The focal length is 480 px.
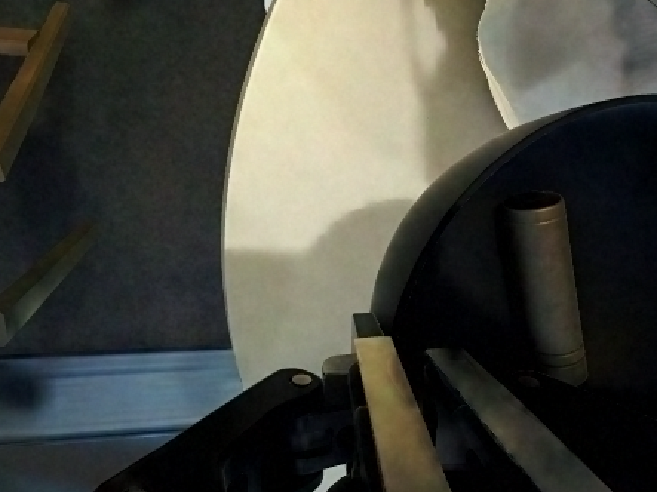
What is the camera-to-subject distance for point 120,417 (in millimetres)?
1194

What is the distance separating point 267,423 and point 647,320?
210 millimetres

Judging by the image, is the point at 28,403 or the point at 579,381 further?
the point at 28,403

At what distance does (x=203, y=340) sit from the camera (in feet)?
3.965

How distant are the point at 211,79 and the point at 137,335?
2.091 ft

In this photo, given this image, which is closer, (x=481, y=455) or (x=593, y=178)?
(x=481, y=455)

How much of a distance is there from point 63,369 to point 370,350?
3.988 ft

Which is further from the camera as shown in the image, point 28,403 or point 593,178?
point 28,403

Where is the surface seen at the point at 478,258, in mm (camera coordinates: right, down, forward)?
(67, 5, 224)

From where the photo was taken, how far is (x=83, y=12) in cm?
91.5

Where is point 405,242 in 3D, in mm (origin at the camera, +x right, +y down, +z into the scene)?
(24, -2, 157)

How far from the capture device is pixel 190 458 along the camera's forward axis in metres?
0.091

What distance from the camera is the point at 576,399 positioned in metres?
0.118

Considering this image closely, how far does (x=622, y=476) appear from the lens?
109mm

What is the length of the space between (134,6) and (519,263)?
39.74 inches

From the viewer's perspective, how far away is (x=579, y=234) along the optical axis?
236 mm

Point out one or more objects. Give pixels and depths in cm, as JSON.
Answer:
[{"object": "small torch", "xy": [552, 285], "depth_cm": 21.0}]

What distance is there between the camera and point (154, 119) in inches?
39.99
